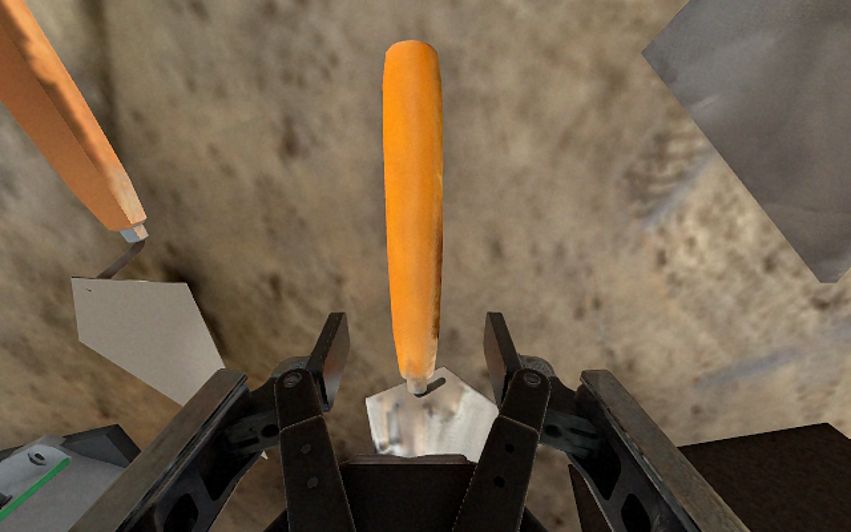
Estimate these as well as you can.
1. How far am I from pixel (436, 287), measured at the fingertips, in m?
0.020 m
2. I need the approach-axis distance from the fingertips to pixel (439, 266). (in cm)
2.0 cm
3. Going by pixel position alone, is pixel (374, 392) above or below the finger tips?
Below
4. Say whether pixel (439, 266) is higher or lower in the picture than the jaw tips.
Higher
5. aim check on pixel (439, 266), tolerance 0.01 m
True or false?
False
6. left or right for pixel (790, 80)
Right
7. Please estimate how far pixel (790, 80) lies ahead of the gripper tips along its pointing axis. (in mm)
34 mm
